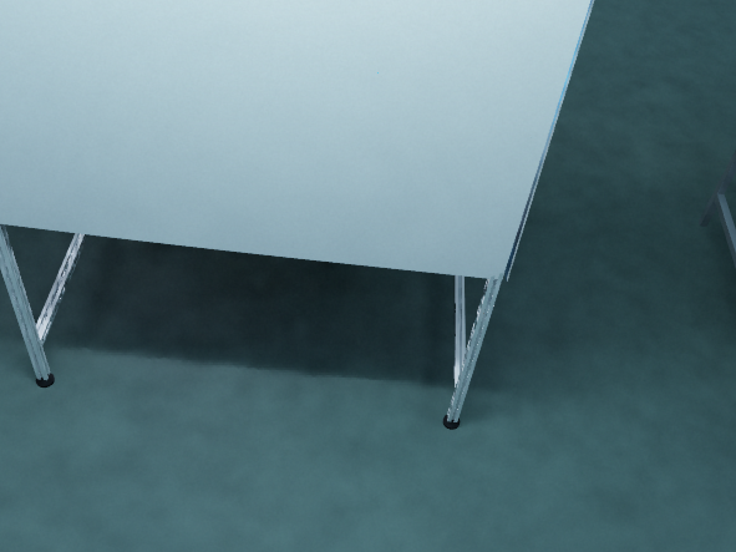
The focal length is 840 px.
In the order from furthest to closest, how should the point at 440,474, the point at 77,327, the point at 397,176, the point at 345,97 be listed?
the point at 77,327 > the point at 440,474 > the point at 397,176 > the point at 345,97

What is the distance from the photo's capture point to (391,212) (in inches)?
75.07

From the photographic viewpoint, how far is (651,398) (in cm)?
267.2

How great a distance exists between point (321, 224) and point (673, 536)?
1.35m

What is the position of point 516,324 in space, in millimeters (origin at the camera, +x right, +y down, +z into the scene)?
(500, 164, 2831)

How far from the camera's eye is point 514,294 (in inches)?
115.13

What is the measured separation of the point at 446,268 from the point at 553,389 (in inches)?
32.84

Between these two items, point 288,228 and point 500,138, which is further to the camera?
point 288,228

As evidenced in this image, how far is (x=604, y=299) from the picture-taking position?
2.95m

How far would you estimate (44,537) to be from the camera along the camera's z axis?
7.162ft

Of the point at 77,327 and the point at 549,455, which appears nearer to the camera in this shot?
the point at 549,455

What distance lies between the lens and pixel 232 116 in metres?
1.74

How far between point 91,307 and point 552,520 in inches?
61.41

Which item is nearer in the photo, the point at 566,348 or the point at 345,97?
the point at 345,97

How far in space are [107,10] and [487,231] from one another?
0.92m

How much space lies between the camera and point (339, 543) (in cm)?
224.2

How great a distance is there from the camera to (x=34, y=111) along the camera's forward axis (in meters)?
1.77

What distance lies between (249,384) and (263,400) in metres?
0.07

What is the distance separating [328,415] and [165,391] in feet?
1.61

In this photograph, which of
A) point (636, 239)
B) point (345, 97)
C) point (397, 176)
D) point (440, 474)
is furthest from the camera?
point (636, 239)

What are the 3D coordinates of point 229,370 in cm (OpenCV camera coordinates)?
(-42.2, 29.0, 259.4)

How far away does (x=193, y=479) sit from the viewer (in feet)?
7.66

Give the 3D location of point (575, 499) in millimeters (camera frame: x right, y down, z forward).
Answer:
(599, 642, 2398)
